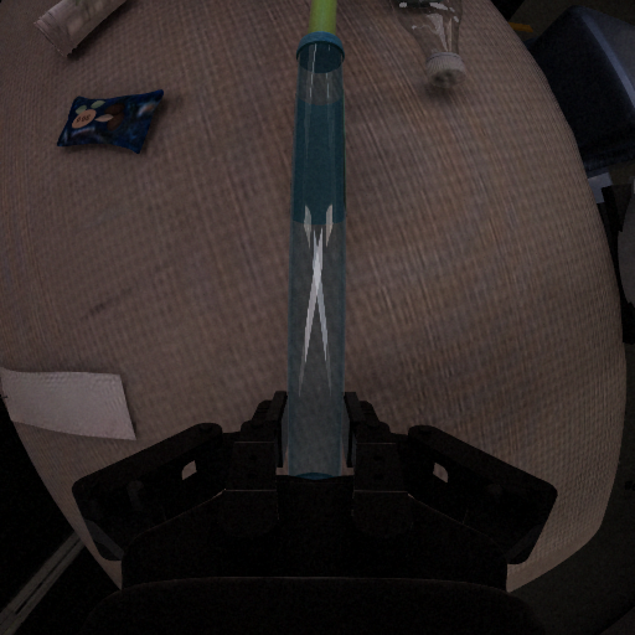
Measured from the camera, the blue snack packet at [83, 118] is 19 cm away.
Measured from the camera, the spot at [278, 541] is 5 cm away.
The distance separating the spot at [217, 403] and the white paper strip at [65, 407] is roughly 17 cm.
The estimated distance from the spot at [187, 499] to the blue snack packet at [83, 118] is 31 cm.
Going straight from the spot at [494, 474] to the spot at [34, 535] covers 95 cm.
